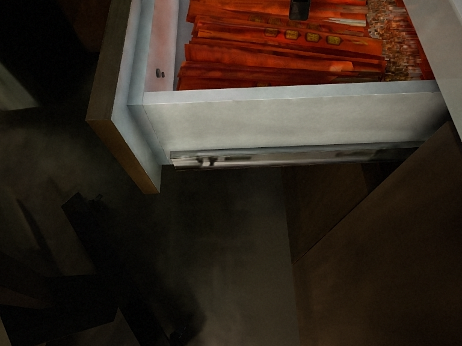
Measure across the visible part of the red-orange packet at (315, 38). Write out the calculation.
Physical size: about 22.9 cm
Edge pixels: (197, 24), (381, 47)
Size in the image = sqrt((381 - 197)^2 + (47 - 24)^2) = 185 px
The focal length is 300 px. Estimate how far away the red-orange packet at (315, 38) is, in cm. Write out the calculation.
Depth = focal length * physical size / size in the image = 300 * 22.9 / 185 = 37.1 cm
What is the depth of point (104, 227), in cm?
103.0
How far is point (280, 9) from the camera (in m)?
0.40
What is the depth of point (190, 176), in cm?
110.5
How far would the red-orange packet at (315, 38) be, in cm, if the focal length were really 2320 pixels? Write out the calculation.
Depth = focal length * physical size / size in the image = 2320 * 22.9 / 185 = 287.2 cm
